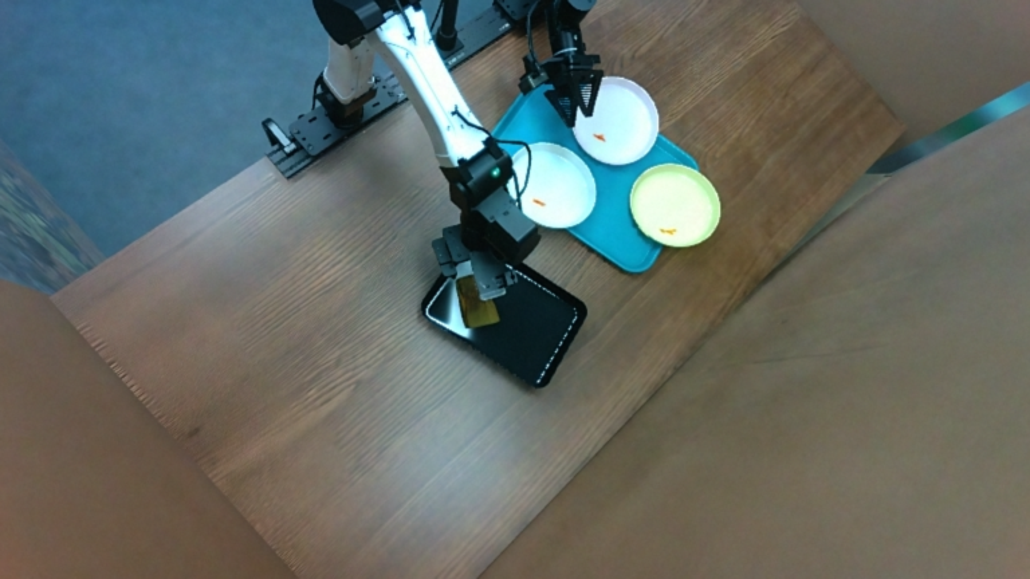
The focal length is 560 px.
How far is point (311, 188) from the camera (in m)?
1.027
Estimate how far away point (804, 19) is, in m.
1.369
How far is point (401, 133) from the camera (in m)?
1.086
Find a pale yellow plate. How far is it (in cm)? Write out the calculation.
Location: (669, 193)
Edges: (630, 205), (720, 205)
Size in pixels = 720 - 630 = 90 px
Physical size ≈ 18.3 cm
Distance = focal length * physical size / size in pixels = 560 * 18.3 / 90 = 113.9 cm
